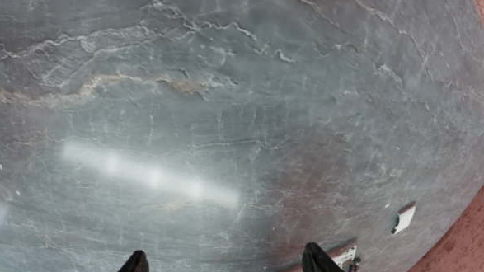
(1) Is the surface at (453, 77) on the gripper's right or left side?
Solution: right
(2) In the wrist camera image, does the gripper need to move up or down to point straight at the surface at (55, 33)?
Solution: up
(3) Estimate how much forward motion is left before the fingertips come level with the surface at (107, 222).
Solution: around 3.2 in
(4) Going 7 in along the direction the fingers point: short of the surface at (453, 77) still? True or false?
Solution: false
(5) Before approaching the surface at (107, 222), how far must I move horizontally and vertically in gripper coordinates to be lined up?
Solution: left: 4.0 in, down: 2.5 in
